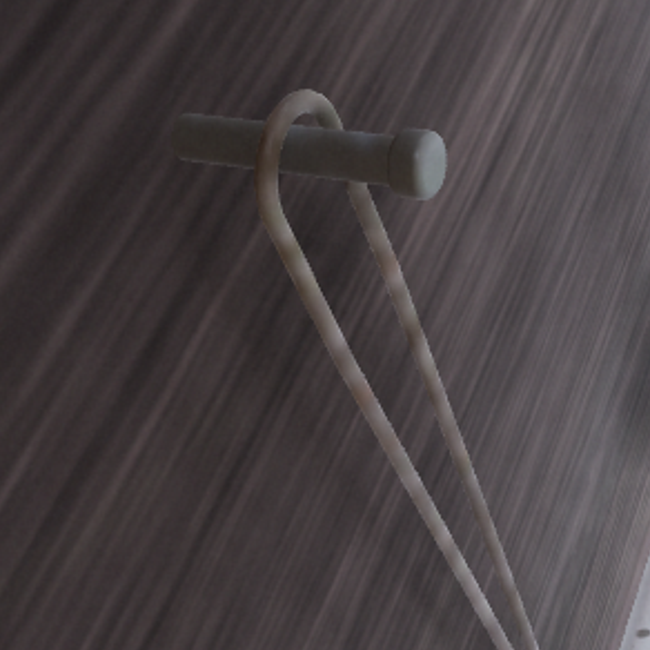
<question>How far away from the viewer does point (562, 152) sit? No need to be exact. Don't use digits.</question>
<answer>Ten inches.</answer>
<question>Could you tell me how far apart point (116, 223) and point (183, 608) really are? No need to be exact. Don't use digits.</question>
<answer>Two inches.</answer>
<question>delta depth point (606, 321) vs point (359, 542)? No need to be exact. Don't use digits.</question>
<answer>Four inches.</answer>
<question>the depth at point (183, 608)? No need to be exact. Don't use digits.</question>
<answer>Six inches.</answer>
<question>From the camera's point of view, is point (205, 172) more than 10 inches away?</question>
<answer>No.</answer>
<question>Give the depth of point (96, 205) relative to the camera. No need to be exact. Don't use digits.</question>
<answer>Five inches.</answer>
